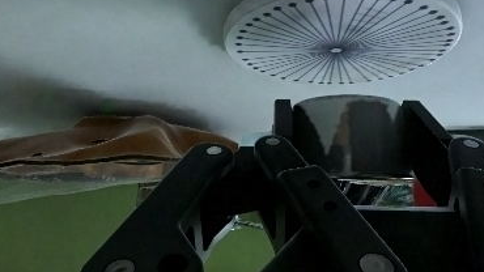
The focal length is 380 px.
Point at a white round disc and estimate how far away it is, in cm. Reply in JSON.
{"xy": [372, 21], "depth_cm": 14.9}
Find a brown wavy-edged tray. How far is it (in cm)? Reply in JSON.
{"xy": [76, 144], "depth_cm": 29.5}
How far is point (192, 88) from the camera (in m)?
0.26
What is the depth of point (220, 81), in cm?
25.0
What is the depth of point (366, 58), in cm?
18.4
